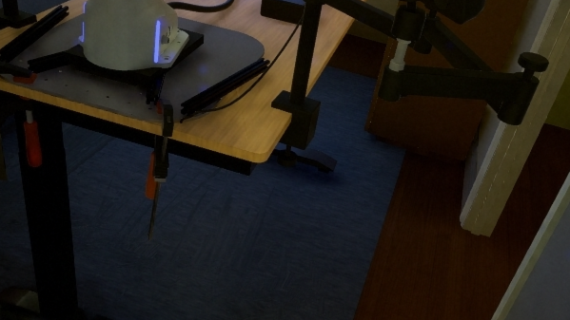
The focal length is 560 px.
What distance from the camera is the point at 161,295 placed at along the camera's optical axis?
1.603 metres

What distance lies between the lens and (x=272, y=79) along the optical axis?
1139 millimetres

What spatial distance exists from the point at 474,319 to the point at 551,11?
95.2 centimetres

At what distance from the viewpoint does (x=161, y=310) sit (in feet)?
5.115

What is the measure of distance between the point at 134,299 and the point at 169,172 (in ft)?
2.014

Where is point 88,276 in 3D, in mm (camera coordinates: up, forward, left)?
(-335, 1620, 565)

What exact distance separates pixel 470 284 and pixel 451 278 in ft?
0.207

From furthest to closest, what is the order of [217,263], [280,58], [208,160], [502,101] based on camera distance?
[217,263], [280,58], [208,160], [502,101]

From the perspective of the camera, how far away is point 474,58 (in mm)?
666

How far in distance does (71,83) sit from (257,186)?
1159mm

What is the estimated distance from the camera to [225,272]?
5.616 feet

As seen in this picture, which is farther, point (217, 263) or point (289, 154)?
point (217, 263)

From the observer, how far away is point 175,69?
1097 millimetres

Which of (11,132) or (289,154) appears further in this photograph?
(11,132)

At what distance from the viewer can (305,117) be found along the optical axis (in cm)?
102.2

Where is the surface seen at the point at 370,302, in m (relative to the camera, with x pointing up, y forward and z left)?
(-0.434, 1.710, -0.260)

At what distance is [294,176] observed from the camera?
2186 millimetres

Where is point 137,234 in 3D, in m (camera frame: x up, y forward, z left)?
(-0.236, 1.793, 0.468)

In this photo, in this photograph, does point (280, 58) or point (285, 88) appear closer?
point (285, 88)

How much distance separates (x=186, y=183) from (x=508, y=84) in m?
1.600

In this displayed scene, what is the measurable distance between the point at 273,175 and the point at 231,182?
0.575 ft

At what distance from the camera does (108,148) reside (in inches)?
84.63

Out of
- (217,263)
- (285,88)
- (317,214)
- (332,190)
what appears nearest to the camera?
(285,88)
